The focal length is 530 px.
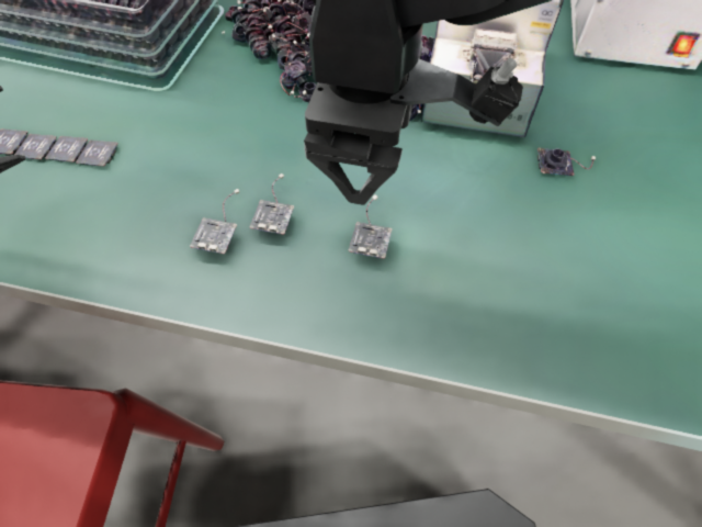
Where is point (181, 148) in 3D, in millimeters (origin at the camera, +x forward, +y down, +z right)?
(636, -138, -204)

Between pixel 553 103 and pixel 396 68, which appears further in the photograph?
pixel 553 103

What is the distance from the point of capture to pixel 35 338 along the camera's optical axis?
1.322 meters

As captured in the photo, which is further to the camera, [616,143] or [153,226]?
[616,143]

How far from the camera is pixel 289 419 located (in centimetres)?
121.1

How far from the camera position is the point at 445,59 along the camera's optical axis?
59.3 centimetres

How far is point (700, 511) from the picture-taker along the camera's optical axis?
110.5 centimetres

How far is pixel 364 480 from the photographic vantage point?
1.141 meters

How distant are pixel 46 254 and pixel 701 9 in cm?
80.0

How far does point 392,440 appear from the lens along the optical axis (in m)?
1.185

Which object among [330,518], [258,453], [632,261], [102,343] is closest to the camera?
[632,261]

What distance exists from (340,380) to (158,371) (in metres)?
0.439

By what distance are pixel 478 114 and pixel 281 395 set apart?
100.1 cm

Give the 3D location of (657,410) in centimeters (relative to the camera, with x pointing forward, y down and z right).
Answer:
(46.6, 12.9, 27.0)

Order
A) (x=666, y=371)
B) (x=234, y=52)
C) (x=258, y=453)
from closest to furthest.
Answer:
1. (x=666, y=371)
2. (x=234, y=52)
3. (x=258, y=453)

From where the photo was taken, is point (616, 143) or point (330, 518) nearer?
point (616, 143)

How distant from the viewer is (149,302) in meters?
0.526

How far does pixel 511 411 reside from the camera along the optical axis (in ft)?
3.997

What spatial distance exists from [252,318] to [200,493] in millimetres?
786

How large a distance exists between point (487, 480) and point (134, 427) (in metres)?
0.735

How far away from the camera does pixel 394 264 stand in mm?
548

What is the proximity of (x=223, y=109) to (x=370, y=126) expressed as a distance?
38.4 centimetres

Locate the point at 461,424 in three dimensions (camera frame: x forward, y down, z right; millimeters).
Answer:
(1203, 365, 250)
